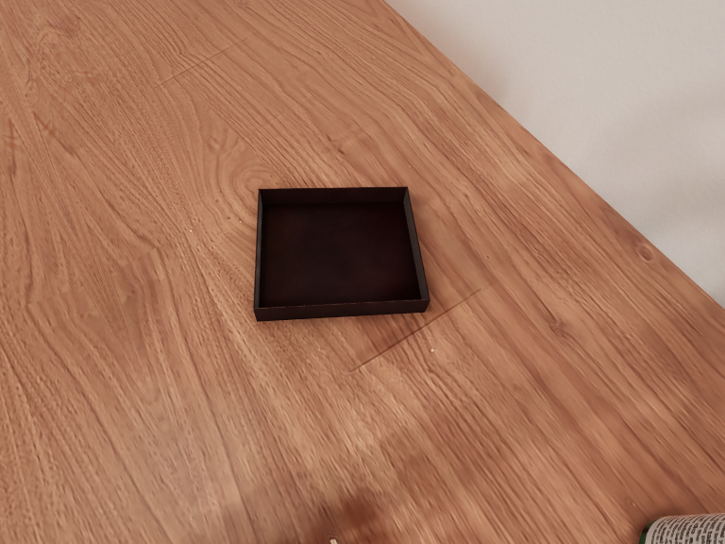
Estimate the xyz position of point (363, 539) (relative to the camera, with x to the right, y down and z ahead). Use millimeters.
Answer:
(1, 161, 260)

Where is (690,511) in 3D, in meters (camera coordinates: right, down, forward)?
(0.214, 0.156, 0.282)

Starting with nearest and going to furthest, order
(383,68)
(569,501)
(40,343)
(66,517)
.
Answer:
(66,517) < (569,501) < (40,343) < (383,68)

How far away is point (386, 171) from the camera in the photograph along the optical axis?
0.422 m

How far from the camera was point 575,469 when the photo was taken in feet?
0.952

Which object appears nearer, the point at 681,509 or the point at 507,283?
the point at 681,509

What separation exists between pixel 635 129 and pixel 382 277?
25.5 cm

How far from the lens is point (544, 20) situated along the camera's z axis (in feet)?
1.330

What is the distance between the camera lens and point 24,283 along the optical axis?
1.084 feet

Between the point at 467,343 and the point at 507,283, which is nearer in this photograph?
the point at 467,343

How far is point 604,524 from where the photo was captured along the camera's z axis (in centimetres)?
27.4

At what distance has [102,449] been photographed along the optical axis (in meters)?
0.275

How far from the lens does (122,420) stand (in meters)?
0.285

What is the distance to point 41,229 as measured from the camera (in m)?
0.357

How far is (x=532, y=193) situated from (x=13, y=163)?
1.588ft

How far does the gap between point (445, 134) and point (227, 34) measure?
295 millimetres

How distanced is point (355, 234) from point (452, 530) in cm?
23.0
